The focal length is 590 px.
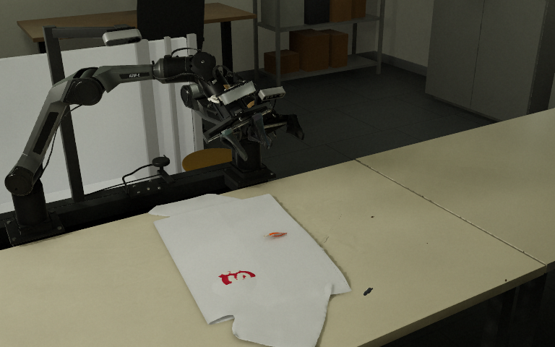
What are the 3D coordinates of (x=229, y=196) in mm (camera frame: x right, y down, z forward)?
(-133, 65, 1635)

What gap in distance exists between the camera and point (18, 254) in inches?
54.36

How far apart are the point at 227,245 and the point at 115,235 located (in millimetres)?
289

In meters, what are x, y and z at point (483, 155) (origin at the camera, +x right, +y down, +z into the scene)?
(0.661, -0.059, 1.886)

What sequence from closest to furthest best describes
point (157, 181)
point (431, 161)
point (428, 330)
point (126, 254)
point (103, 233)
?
point (126, 254)
point (103, 233)
point (157, 181)
point (431, 161)
point (428, 330)

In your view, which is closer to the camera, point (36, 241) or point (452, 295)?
point (452, 295)

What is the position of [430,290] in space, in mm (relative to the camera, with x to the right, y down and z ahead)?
(321, 245, 1238)

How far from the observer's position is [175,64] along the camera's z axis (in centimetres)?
128.8

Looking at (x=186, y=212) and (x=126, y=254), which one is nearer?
(x=126, y=254)

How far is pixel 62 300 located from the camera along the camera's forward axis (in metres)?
1.218

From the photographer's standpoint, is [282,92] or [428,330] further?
[428,330]

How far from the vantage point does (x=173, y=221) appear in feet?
4.927

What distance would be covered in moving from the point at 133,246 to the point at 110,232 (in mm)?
100

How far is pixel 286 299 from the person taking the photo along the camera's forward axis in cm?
120.2

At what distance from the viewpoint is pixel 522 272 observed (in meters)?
1.295

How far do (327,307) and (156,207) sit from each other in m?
0.610

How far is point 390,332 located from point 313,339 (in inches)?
5.93

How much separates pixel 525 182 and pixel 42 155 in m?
1.306

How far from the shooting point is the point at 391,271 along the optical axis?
1302 millimetres

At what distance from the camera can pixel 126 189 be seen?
5.384 feet

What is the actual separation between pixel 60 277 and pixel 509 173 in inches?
50.35

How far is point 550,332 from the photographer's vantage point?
223.9cm

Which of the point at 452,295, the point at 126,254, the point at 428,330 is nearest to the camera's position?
the point at 452,295
